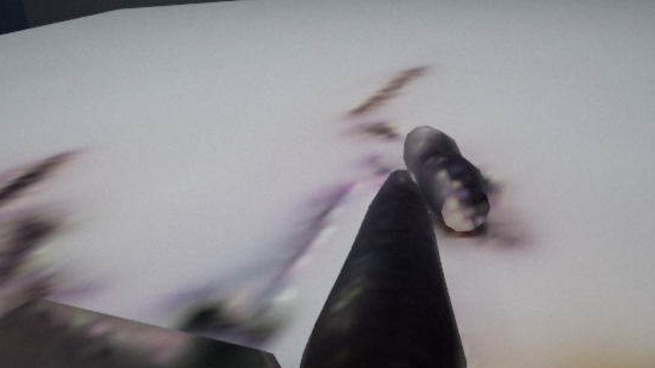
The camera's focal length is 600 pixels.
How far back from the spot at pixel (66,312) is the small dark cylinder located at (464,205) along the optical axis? ~6.4 cm
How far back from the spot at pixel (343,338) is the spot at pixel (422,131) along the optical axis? ~15.4 cm
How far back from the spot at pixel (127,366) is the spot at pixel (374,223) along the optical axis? ~4.8 cm
